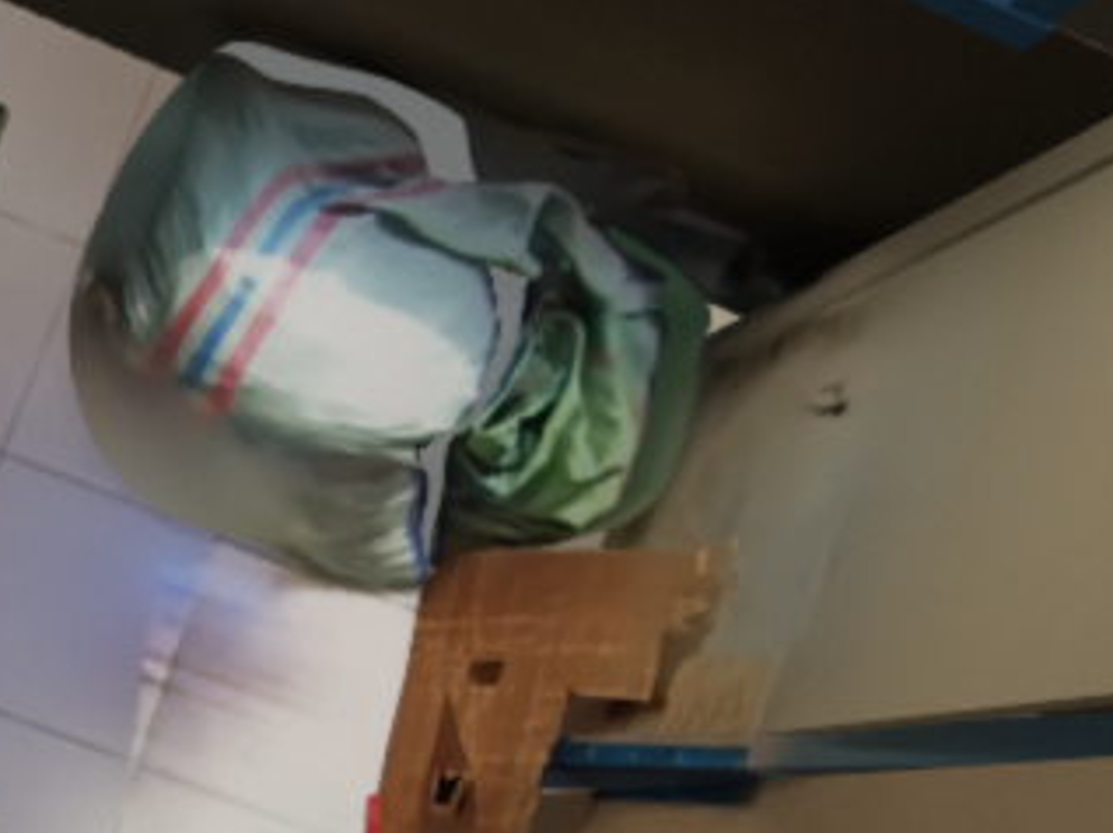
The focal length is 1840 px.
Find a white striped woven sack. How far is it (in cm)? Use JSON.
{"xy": [299, 404], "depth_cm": 219.2}
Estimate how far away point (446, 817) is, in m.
2.210
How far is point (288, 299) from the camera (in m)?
2.216
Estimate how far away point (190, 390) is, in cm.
222.3
